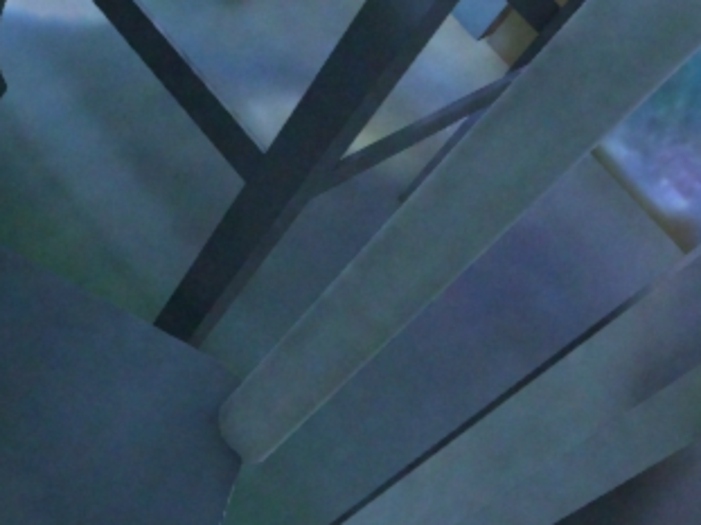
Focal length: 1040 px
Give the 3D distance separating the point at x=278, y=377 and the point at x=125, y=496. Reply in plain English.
The real-world distance between the point at x=278, y=377 and the point at x=125, y=496 is approximately 3.4 inches.
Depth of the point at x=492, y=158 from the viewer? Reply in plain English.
The depth of the point at x=492, y=158 is 13.5 inches.
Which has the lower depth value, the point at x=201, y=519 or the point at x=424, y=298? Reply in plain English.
When the point at x=201, y=519 and the point at x=424, y=298 are compared by distance to the camera, the closer is the point at x=424, y=298.
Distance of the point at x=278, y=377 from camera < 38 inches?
Yes.
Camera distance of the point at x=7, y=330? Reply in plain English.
Along the camera's viewing axis, the point at x=7, y=330 is 18.4 inches out.
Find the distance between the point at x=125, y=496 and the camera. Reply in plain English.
The point at x=125, y=496 is at a depth of 17.8 inches.
